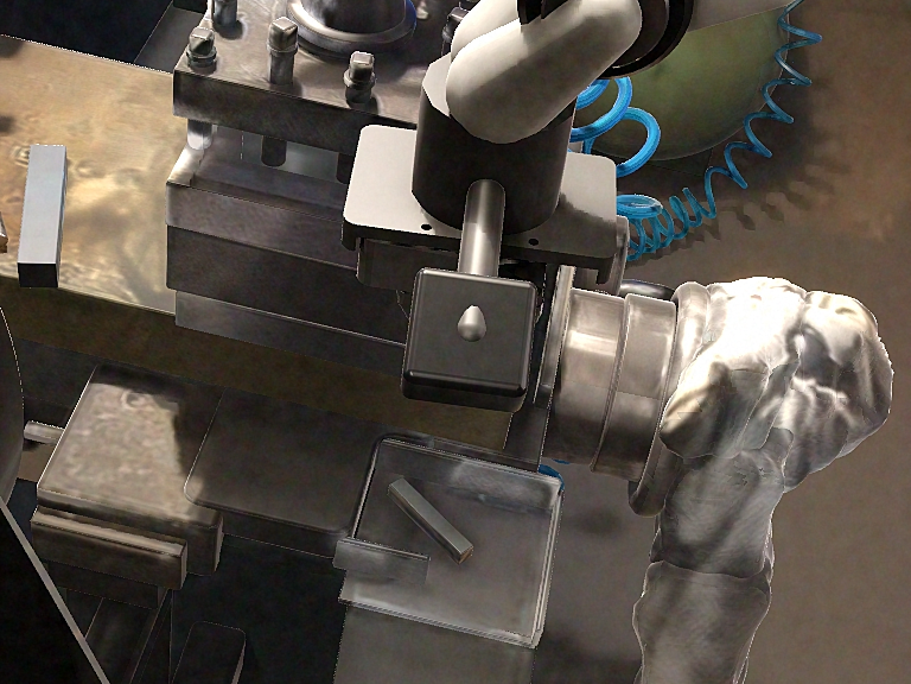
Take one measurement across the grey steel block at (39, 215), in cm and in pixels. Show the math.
True size ≈ 2.2 cm
Opposite edges: (22, 214), (63, 218)
Size in pixels = √((63 - 22)² + (218 - 214)²) = 41 px
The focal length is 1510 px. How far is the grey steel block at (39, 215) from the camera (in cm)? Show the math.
Distance = focal length · true size / size in pixels = 1510 · 2.2 / 41 = 81.0 cm
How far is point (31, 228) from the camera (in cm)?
81.5
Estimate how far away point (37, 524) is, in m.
0.78
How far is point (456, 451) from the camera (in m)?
0.84
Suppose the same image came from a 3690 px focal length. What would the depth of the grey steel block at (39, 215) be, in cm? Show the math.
Distance = focal length · true size / size in pixels = 3690 · 2.2 / 41 = 198.0 cm
